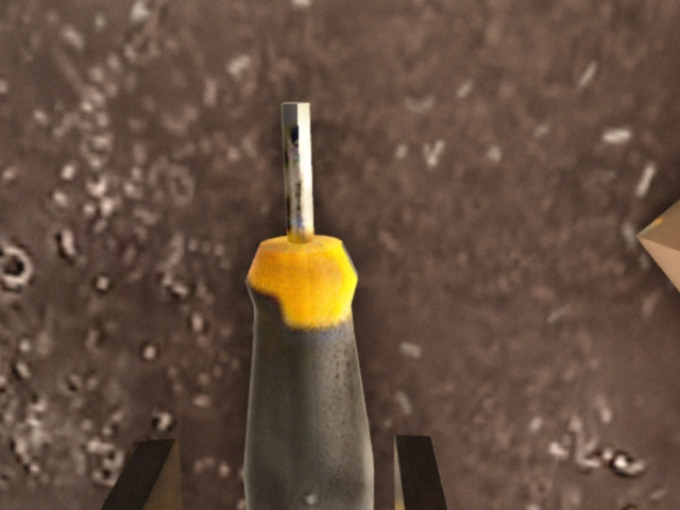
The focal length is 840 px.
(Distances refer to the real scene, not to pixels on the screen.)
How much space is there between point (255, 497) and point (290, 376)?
2.7 centimetres

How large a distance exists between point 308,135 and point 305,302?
3.1 centimetres

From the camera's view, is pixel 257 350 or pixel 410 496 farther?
pixel 257 350

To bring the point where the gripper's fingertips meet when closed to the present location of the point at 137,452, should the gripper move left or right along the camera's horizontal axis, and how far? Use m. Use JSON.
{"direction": "left", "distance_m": 0.027}

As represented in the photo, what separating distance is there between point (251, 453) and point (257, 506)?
0.011 m

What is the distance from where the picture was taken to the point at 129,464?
0.481 feet

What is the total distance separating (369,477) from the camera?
0.547 ft

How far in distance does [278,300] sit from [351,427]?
0.029m

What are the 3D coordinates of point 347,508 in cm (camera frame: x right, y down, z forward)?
(0.2, 4.9, 16.2)

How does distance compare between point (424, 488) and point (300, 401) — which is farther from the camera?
point (300, 401)

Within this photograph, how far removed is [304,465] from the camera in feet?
0.518

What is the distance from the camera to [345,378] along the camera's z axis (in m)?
0.160

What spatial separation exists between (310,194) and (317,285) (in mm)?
17

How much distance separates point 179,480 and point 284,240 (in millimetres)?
49

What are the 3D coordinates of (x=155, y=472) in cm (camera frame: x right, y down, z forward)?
(-3.1, 3.7, 14.4)

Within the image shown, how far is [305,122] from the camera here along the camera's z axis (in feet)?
0.501

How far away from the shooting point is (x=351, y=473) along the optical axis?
162 millimetres

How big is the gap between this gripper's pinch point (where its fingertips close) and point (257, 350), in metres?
0.026

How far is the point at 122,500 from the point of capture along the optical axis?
0.440ft

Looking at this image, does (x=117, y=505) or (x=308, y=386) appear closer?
(x=117, y=505)

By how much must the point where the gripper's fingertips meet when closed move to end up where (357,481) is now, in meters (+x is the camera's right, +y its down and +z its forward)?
(0.013, 0.001, 0.003)

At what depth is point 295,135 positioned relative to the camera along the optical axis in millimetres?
153

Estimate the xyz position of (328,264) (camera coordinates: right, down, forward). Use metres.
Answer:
(-0.002, 0.002, 0.154)

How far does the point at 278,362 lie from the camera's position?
0.157 metres
